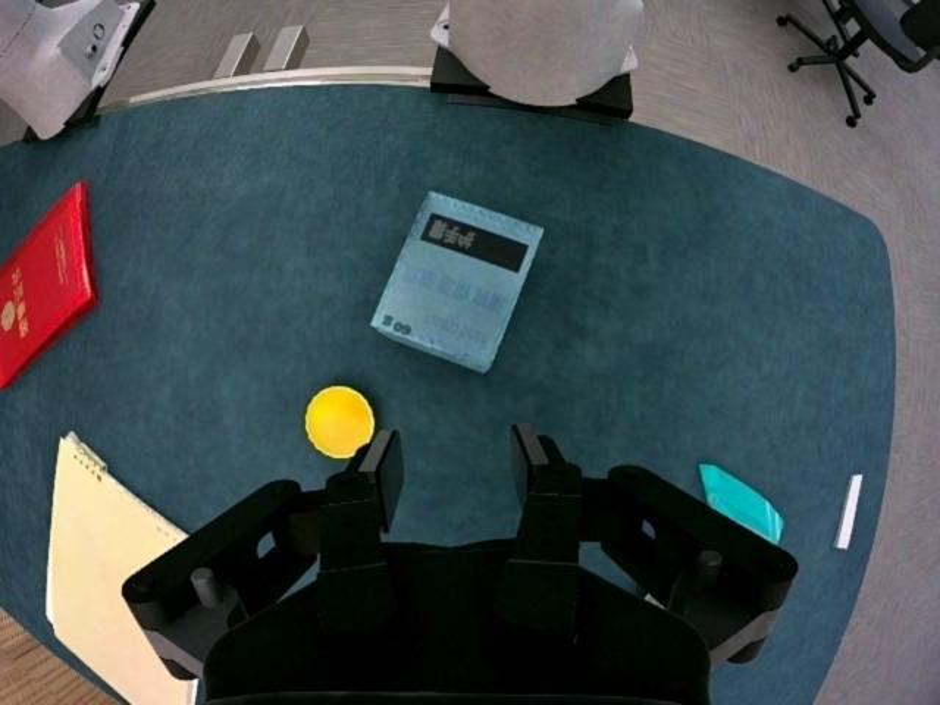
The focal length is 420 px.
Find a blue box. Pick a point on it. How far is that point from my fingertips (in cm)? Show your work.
Where the fingertips would meet: pixel (456, 457), depth ≈ 14.9 cm
Blue box: pixel (447, 297), depth ≈ 22.4 cm
Ahead = object depth - fingertip depth = 22.4 - 14.9 = 7.5 cm
Right of the fingertips ≈ -0.7 cm
Down from the fingertips ≈ -6.8 cm
Straight-line distance = √(ahead² + right² + down²) = √(7.5² + (-0.7)² + (-6.8)²) = 10.1 cm
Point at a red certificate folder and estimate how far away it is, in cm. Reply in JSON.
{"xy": [56, 294], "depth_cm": 27.9}
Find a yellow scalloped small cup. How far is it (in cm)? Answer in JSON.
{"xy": [342, 431], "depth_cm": 28.3}
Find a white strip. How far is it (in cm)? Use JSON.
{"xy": [843, 533], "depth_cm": 27.6}
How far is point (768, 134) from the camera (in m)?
1.111
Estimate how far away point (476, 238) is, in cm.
22.7
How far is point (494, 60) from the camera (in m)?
0.268
